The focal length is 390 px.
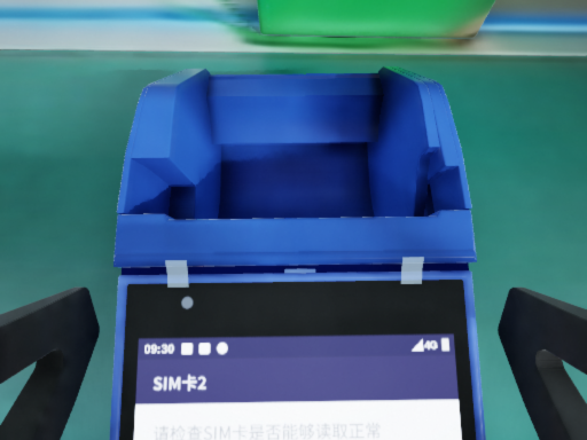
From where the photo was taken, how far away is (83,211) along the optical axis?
14.9 cm

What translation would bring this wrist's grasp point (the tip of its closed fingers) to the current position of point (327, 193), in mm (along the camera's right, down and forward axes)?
(11, -32, 50)

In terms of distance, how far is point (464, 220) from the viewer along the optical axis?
0.290 feet

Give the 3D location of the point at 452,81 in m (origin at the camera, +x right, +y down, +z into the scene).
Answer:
(0.068, -0.059, 0.169)

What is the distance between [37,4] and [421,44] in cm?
17.8

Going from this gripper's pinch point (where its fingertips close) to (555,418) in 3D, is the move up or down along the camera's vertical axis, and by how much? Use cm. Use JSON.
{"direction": "down", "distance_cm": 1.7}

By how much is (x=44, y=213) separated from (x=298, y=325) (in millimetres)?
117

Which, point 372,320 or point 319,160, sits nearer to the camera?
point 372,320

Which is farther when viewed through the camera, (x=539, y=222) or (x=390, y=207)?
(x=539, y=222)

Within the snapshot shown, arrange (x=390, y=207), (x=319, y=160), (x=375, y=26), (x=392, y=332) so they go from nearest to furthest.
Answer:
(x=392, y=332) → (x=390, y=207) → (x=319, y=160) → (x=375, y=26)

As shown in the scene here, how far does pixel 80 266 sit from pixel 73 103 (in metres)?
0.071

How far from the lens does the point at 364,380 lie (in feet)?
0.277

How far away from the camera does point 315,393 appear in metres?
0.084

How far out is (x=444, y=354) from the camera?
0.085m

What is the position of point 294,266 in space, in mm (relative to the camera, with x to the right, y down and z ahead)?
(0, 11, 90)

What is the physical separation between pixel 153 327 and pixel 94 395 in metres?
0.063

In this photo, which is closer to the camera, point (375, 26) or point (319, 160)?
point (319, 160)

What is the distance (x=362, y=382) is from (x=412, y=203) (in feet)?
0.158

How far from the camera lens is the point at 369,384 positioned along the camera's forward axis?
84mm

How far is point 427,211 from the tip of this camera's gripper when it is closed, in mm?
43

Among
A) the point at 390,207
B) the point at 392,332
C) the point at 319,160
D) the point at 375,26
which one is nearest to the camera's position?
the point at 392,332

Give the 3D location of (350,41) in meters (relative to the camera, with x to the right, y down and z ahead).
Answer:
(0.025, -0.080, 0.176)

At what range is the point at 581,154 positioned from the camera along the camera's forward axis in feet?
0.517

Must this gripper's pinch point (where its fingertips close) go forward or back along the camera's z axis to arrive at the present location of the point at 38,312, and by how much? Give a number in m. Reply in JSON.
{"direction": "back", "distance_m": 0.021}

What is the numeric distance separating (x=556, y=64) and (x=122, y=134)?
7.41 inches

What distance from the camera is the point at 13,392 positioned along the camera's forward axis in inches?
5.04

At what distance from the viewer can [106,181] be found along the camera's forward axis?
15.3 centimetres
